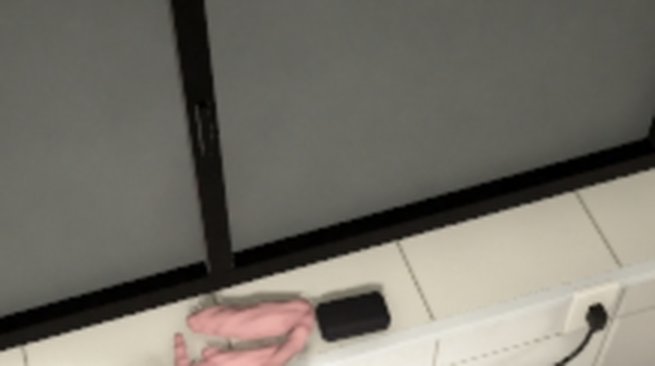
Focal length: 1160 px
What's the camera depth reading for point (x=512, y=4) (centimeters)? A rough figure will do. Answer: 158 cm
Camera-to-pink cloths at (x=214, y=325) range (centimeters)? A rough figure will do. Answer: 178 cm
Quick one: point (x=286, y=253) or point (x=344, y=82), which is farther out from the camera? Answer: point (x=286, y=253)
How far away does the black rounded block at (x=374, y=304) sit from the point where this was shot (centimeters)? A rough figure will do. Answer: 180 cm
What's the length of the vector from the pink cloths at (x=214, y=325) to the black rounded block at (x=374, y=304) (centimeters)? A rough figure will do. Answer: 25 cm
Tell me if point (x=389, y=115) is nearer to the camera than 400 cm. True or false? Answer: true
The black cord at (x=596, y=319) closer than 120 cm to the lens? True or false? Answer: false
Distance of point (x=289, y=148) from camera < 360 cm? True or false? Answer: true
